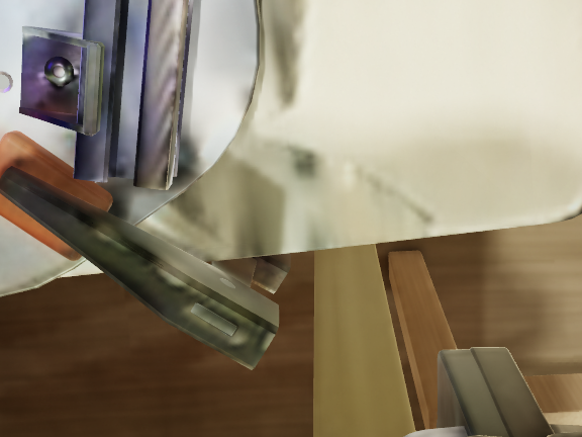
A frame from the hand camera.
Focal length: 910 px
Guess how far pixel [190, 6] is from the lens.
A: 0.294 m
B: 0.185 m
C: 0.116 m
A
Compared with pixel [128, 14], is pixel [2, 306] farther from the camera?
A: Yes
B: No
A
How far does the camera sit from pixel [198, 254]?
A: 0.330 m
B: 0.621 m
A
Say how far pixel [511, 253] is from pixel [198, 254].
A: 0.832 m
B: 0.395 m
A
